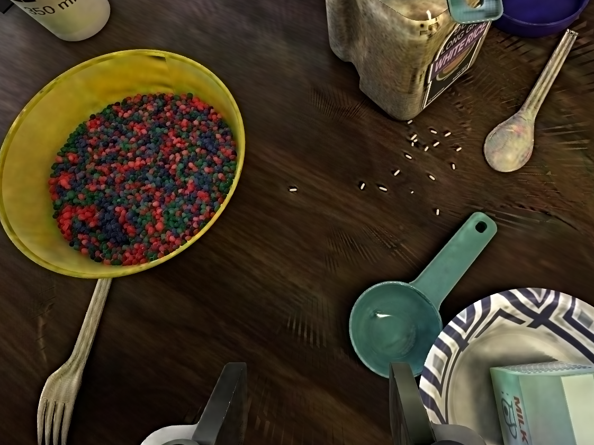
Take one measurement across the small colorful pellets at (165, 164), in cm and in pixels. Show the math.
Physical span ≈ 14.6 cm
Edges: (57, 225), (230, 128)
Span in the image = √((230 − 57)² + (225 − 128)²) = 198 px
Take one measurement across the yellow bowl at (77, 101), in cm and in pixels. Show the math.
Physical span ≈ 17.8 cm
Edges: (9, 237), (229, 91)
Span in the image = √((229 − 9)² + (237 − 91)²) = 264 px
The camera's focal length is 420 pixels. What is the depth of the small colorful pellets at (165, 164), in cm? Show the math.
Distance from the camera = focal length × physical span ÷ span in the image = 420 × 14.6 ÷ 198 = 31.0 cm
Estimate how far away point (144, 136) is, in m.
0.332
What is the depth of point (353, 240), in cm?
33.4
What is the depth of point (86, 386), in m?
0.312
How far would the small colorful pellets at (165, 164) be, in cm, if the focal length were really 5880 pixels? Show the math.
Distance from the camera = focal length × physical span ÷ span in the image = 5880 × 14.6 ÷ 198 = 433.6 cm
